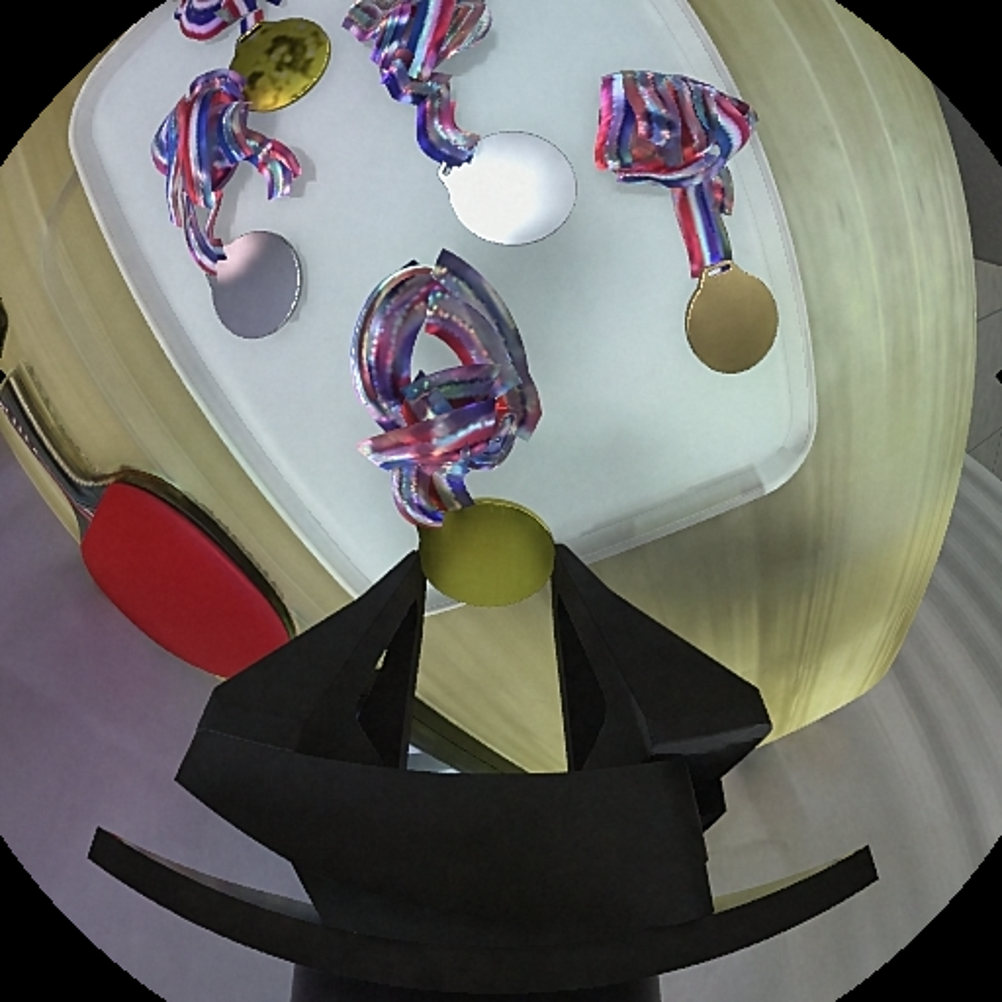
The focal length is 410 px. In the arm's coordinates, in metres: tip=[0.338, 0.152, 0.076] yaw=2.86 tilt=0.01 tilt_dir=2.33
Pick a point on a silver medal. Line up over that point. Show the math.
Silver medal: pixel (494, 171)
Spot straight below the gripper: (490, 477)
Error right in the image: about 0.002 m
Error up in the image: about 0.112 m
Image right, in the arm's axes = (cos(yaw), sin(yaw)) = (cos(2.86), sin(2.86)) = (-0.961, 0.278)
Image up, in the arm's axes = (-sin(yaw), cos(yaw)) = (-0.278, -0.961)
Move = error right * image right + error up * image up = 0.002 * (-0.961, 0.278) + 0.112 * (-0.278, -0.961) = (-0.033, -0.107) m
New position = tip + move = (0.338, 0.152) + (-0.033, -0.107) = (0.305, 0.045) m
Distance to move = sqrt((-0.033)^2 + (-0.107)^2) = 0.112 m
Lined up to begin with (within 0.02 m)? 0.112 >= 0.02, so no
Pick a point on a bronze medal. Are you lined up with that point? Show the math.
Bronze medal: pixel (668, 132)
Spot straight below the gripper: (490, 477)
Error right in the image: about 0.049 m
Error up in the image: about 0.125 m
Image right, in the arm's axes = (cos(yaw), sin(yaw)) = (cos(2.86), sin(2.86)) = (-0.961, 0.278)
Image up, in the arm's axes = (-sin(yaw), cos(yaw)) = (-0.278, -0.961)
Move = error right * image right + error up * image up = 0.049 * (-0.961, 0.278) + 0.125 * (-0.278, -0.961) = (-0.082, -0.107) m
New position = tip + move = (0.338, 0.152) + (-0.082, -0.107) = (0.256, 0.045) m
Distance to move = sqrt((-0.082)^2 + (-0.107)^2) = 0.135 m
Lined up (within 0.02 m)? 0.135 >= 0.02, so no
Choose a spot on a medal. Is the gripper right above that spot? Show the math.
Medal: pixel (214, 145)
Spot straight below the gripper: (490, 477)
Error right in the image: about -0.088 m
Error up in the image: about 0.137 m
Image right, in the arm's axes = (cos(yaw), sin(yaw)) = (cos(2.86), sin(2.86)) = (-0.961, 0.278)
Image up, in the arm's axes = (-sin(yaw), cos(yaw)) = (-0.278, -0.961)
Move = error right * image right + error up * image up = -0.088 * (-0.961, 0.278) + 0.137 * (-0.278, -0.961) = (0.046, -0.156) m
New position = tip + move = (0.338, 0.152) + (0.046, -0.156) = (0.384, -0.004) m
Distance to move = sqrt(0.046^2 + (-0.156)^2) = 0.163 m
Lined up (within 0.02 m)? 0.163 >= 0.02, so no
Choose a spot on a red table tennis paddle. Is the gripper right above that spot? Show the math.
Red table tennis paddle: pixel (141, 533)
Spot straight below the gripper: (490, 477)
Error right in the image: about -0.196 m
Error up in the image: about -0.025 m
Image right, in the arm's axes = (cos(yaw), sin(yaw)) = (cos(2.86), sin(2.86)) = (-0.961, 0.278)
Image up, in the arm's axes = (-sin(yaw), cos(yaw)) = (-0.278, -0.961)
Move = error right * image right + error up * image up = -0.196 * (-0.961, 0.278) + (-0.025) * (-0.278, -0.961) = (0.195, -0.030) m
New position = tip + move = (0.338, 0.152) + (0.195, -0.030) = (0.533, 0.122) m
Distance to move = sqrt(0.195^2 + (-0.030)^2) = 0.197 m
Lined up (within 0.02 m)? 0.197 >= 0.02, so no
